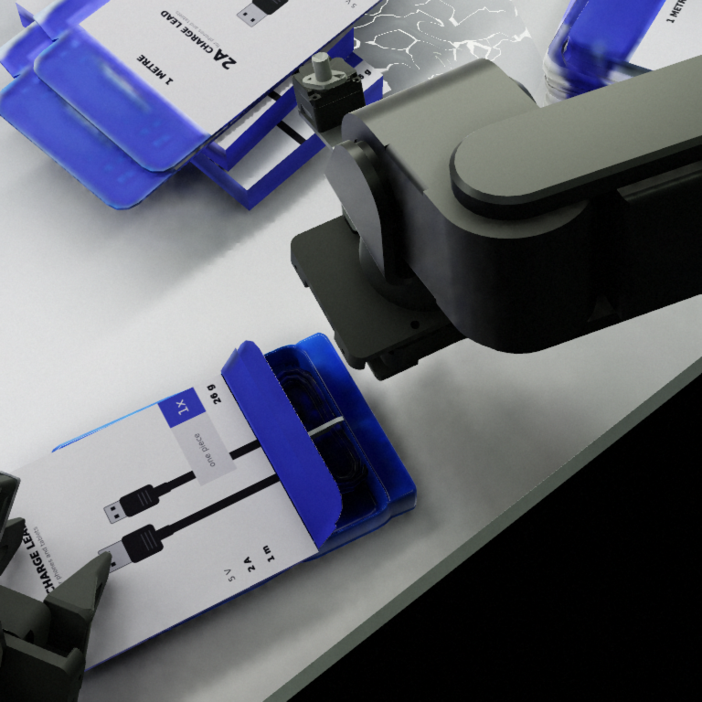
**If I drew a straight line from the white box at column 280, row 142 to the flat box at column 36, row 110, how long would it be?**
around 13 centimetres

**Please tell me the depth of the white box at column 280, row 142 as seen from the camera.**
around 79 centimetres

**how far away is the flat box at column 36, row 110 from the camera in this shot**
around 77 centimetres

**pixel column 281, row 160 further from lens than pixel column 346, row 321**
yep

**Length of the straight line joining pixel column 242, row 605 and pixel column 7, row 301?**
around 20 centimetres

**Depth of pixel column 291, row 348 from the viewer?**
around 74 centimetres

